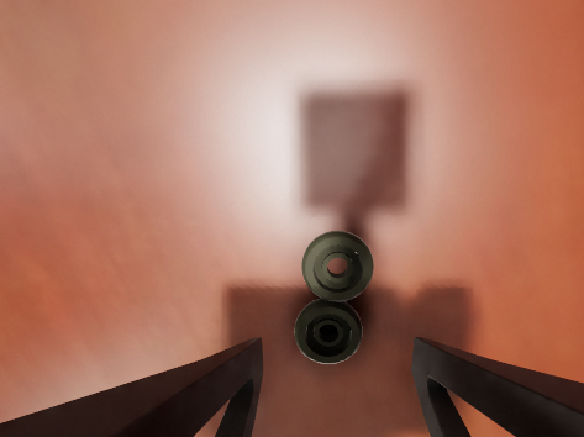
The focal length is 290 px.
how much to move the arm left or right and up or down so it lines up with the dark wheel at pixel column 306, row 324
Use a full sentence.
The lateral and vertical move bringing the gripper in line with the dark wheel at pixel column 306, row 324 is 1.2 cm left and 0.4 cm up.

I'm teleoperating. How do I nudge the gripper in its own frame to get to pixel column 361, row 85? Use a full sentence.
The arm brings its fingertips to pixel column 361, row 85 by translating the gripper 0.8 cm right, 9.3 cm up and 2.2 cm forward.

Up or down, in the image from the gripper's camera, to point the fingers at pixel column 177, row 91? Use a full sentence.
Pointing the TCP at pixel column 177, row 91 means moving it in the image up.

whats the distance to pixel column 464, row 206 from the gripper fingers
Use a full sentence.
Pixel column 464, row 206 sits 7.4 cm from the gripper's fingertips.

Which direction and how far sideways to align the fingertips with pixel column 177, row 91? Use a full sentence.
Compared with the fingertips, pixel column 177, row 91 sits off to the side by 5.8 cm left.

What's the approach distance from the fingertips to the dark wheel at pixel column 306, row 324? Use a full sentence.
The fingertips would come level with the dark wheel at pixel column 306, row 324 after a forward move of 1.3 cm.

